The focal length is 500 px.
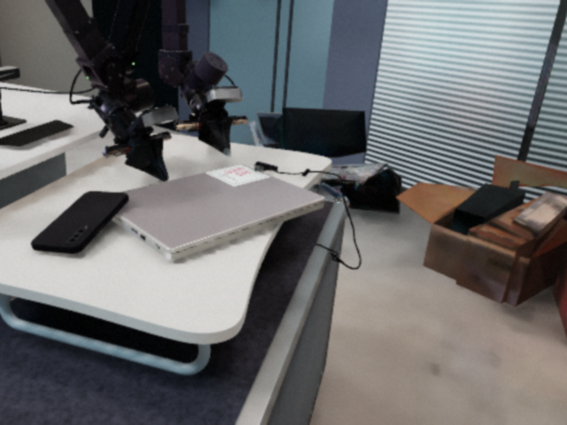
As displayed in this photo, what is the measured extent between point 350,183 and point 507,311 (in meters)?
0.954

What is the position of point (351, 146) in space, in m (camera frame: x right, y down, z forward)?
(0.269, -0.262, 2.026)

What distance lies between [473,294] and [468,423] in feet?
2.313

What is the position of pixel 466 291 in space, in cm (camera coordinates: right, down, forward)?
(71.3, 30.9, 202.0)

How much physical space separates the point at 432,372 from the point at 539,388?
0.303 meters

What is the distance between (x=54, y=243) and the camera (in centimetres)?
66.9

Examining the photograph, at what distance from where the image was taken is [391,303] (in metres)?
1.890

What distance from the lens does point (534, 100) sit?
230.5 centimetres

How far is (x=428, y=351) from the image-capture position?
165.3cm

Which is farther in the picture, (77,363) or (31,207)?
(31,207)

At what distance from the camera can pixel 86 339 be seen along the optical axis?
2.308ft

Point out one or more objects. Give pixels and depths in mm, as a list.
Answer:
- black phone (72,234): 688 mm
- laptop (174,223): 741 mm

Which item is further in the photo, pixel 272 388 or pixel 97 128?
pixel 97 128

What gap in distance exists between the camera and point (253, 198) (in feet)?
2.801

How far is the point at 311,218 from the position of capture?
119.8cm

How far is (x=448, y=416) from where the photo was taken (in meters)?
1.401

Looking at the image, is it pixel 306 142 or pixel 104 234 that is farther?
pixel 306 142

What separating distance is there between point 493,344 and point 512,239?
0.411m
